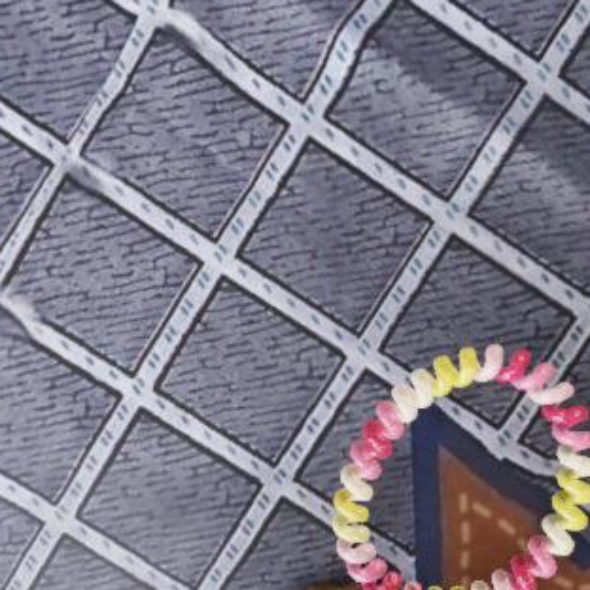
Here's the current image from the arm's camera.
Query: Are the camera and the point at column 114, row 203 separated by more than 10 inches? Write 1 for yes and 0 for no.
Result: 0
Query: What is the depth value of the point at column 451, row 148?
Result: Depth: 6.6 inches.
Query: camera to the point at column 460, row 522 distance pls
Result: 6.4 inches from the camera.
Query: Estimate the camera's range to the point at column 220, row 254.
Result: 6.3 inches, roughly.
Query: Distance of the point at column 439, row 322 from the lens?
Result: It's 6.5 inches away.
